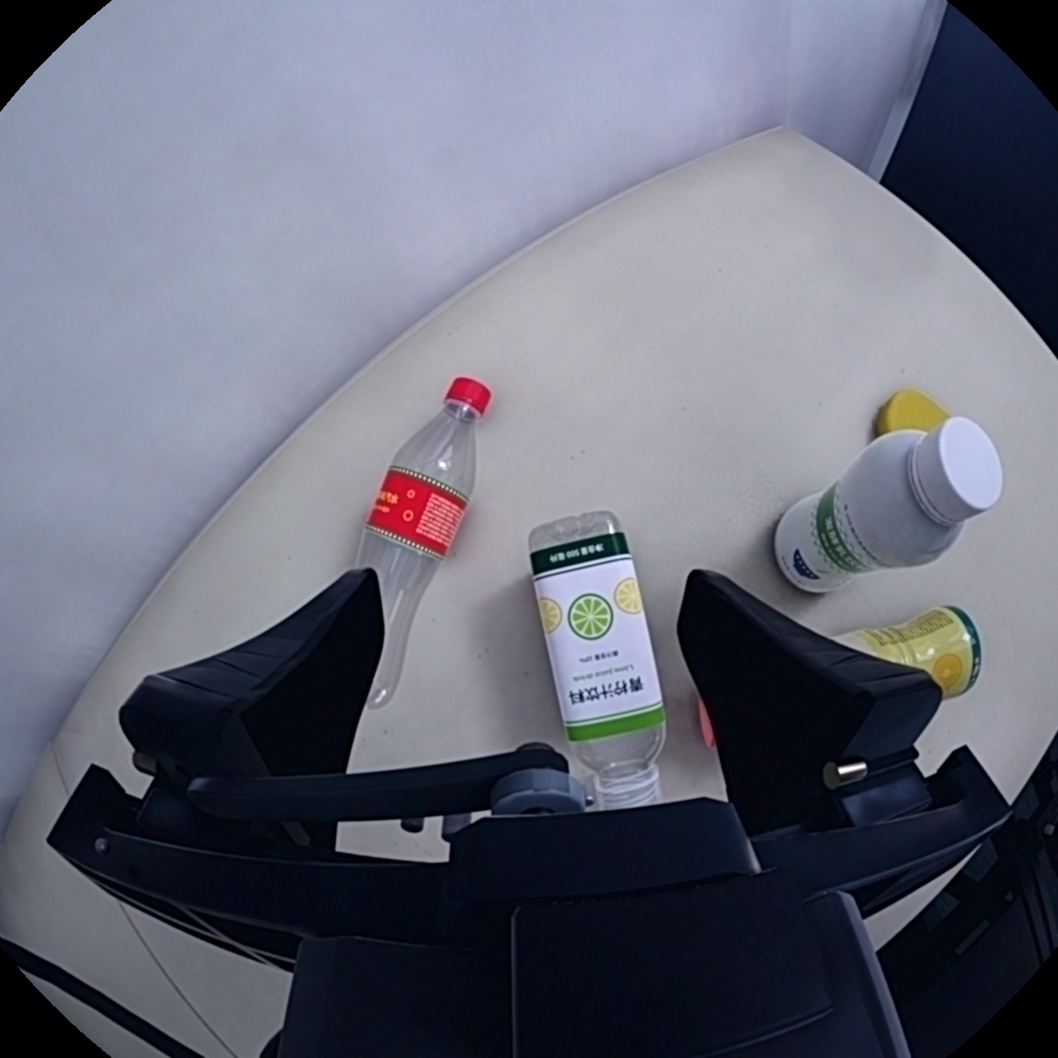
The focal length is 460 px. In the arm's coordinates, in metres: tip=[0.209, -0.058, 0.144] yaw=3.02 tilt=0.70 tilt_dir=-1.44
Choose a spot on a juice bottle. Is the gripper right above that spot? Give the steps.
Juice bottle: pixel (605, 728)
Going straight down, the gripper lands at: (571, 617)
Gap right in the image ≈ 0.019 m
Gap up in the image ≈ -0.061 m
Image right, in the arm's axes = (cos(yaw), sin(yaw)) = (cos(3.02), sin(3.02)) = (-0.993, 0.121)
Image up, in the arm's axes = (-sin(yaw), cos(yaw)) = (-0.121, -0.993)
Move = gap right × image right + gap up × image up = 0.019 × (-0.993, 0.121) + (-0.061) × (-0.121, -0.993) = (-0.011, 0.063) m
Goal = tip + move = (0.209, -0.058) + (-0.011, 0.063) = (0.198, 0.005) m
Length of the move = √((-0.011)² + 0.063²) = 0.064 m
Lined up (within 0.02 m)? 0.064 ≥ 0.02, so no
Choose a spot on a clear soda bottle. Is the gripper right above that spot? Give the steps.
Clear soda bottle: pixel (412, 506)
Going straight down, the gripper lands at: (571, 617)
Gap right in the image ≈ -0.095 m
Gap up in the image ≈ 0.067 m
Image right, in the arm's axes = (cos(yaw), sin(yaw)) = (cos(3.02), sin(3.02)) = (-0.993, 0.121)
Image up, in the arm's axes = (-sin(yaw), cos(yaw)) = (-0.121, -0.993)
Move = gap right × image right + gap up × image up = -0.095 × (-0.993, 0.121) + 0.067 × (-0.121, -0.993) = (0.086, -0.078) m
Goal = tip + move = (0.209, -0.058) + (0.086, -0.078) = (0.295, -0.136) m
Length of the move = √(0.086² + (-0.078)²) = 0.116 m
Lined up (within 0.02 m)? 0.116 ≥ 0.02, so no
